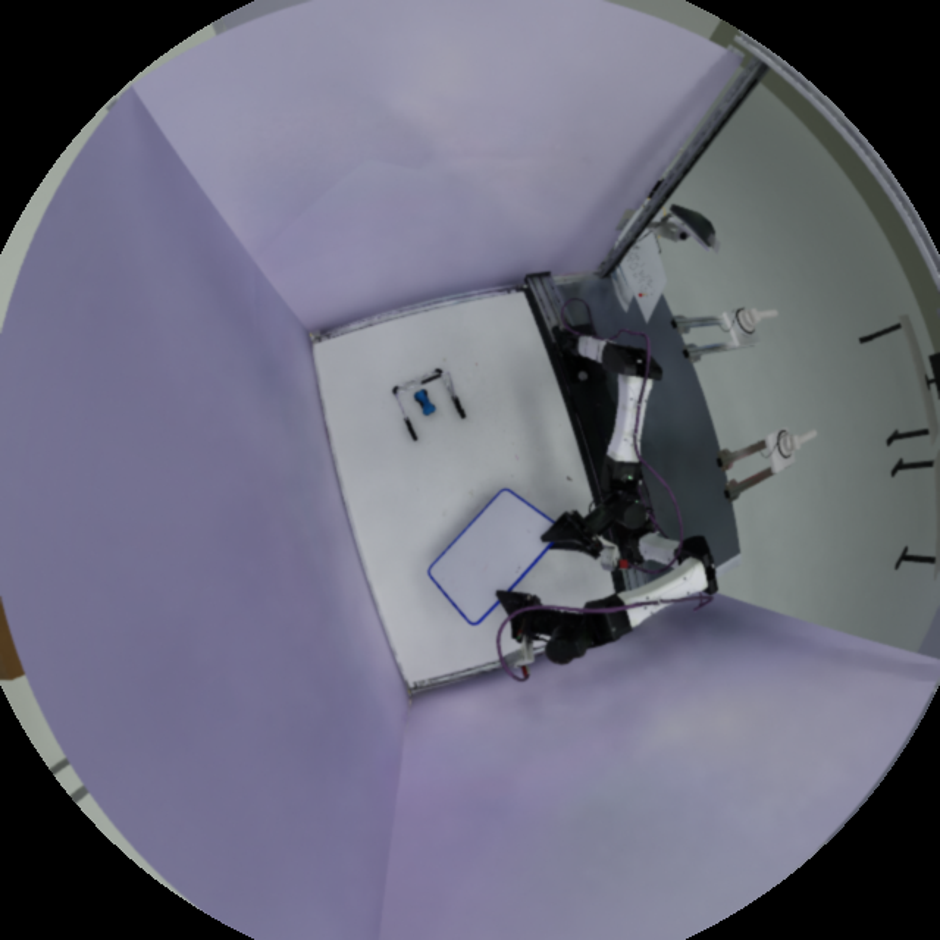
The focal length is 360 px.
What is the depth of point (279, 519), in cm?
54.9
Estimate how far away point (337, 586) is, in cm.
72.4
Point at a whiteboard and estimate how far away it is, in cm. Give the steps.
Pixel: (481, 567)
Edge pixels: (449, 601), (535, 508)
Size in pixels = √((535 − 449)² + (601 − 508)²) = 127 px
Physical size ≈ 30.0 cm
Distance = focal length × physical size ÷ size in pixels = 360 × 30.0 ÷ 127 = 85.0 cm
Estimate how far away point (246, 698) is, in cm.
28.9
